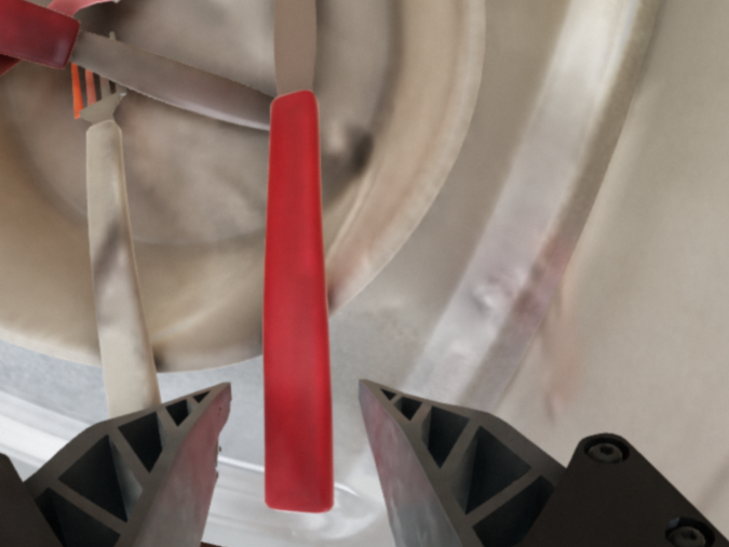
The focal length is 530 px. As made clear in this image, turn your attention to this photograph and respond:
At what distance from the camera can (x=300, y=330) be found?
0.114 metres

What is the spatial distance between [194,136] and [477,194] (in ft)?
0.352

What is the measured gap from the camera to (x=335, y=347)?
219 millimetres

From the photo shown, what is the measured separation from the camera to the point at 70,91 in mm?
164

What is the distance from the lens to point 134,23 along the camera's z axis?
0.156m

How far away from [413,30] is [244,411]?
171mm

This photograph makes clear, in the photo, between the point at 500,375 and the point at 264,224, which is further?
the point at 500,375

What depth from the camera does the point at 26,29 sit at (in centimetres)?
11.1

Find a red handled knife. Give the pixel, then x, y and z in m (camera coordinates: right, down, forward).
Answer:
(308,424), at (-0.011, 0.032, 0.108)

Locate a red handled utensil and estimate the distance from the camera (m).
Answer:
(119, 61), 0.133 m

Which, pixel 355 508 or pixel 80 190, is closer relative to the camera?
pixel 80 190

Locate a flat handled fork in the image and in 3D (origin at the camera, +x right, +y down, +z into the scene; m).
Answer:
[117, 270], at (-0.063, 0.000, 0.126)

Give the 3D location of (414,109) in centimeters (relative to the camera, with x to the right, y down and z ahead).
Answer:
(1.5, -4.7, 14.7)

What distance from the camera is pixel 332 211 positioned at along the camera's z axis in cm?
17.8

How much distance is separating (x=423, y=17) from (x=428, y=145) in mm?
47

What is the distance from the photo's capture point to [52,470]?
60 millimetres

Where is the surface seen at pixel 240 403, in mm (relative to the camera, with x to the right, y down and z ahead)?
(-54, 59, 227)

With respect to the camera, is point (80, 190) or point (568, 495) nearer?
point (568, 495)

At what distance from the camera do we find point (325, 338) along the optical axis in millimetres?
114

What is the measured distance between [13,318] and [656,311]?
191 millimetres
